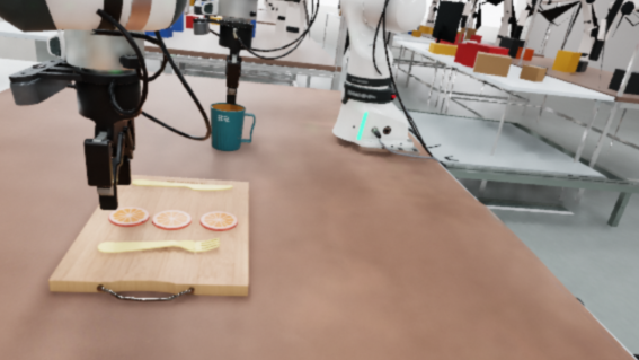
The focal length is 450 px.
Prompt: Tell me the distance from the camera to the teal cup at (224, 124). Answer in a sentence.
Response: It's roughly 101.8cm from the lens.

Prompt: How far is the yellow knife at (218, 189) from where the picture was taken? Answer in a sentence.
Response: The depth is 80.4cm.

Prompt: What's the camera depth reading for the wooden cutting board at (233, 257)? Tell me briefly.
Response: Roughly 61.6cm from the viewpoint.

